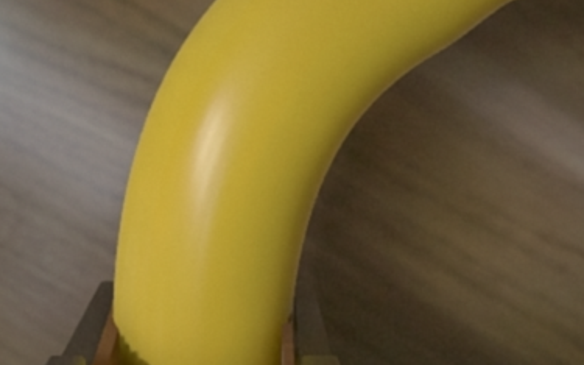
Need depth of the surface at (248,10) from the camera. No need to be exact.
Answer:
17 centimetres.
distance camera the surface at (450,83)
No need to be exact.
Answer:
25 centimetres.
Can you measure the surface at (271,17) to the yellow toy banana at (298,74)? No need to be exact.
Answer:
1 centimetre.
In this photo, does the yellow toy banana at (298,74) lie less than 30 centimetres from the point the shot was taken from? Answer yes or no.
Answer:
Yes.
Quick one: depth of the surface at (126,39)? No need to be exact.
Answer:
24 centimetres.
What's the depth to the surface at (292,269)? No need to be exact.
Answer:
18 centimetres.
